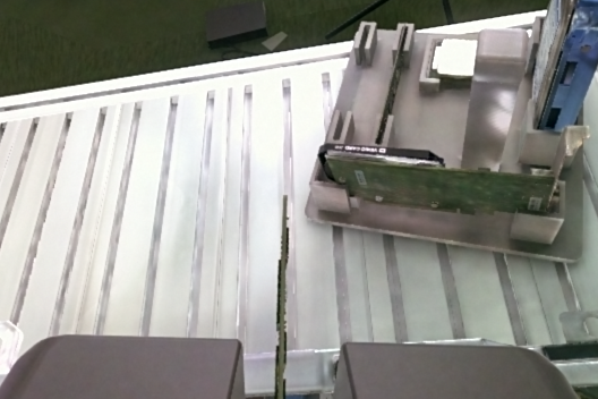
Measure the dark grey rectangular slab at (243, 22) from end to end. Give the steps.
Real size ≈ 20.9 cm
Edges: (206, 31), (265, 17)
Apparent size = √((265 - 206)² + (31 - 17)²) = 61 px
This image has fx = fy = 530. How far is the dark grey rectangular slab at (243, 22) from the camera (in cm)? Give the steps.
Depth = focal length · real size / apparent size = 530 · 20.9 / 61 = 181.6 cm
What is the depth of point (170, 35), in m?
1.897
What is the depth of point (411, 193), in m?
0.393
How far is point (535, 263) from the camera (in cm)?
39.2
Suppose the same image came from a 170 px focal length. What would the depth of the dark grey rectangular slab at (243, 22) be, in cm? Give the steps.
Depth = focal length · real size / apparent size = 170 · 20.9 / 61 = 58.2 cm
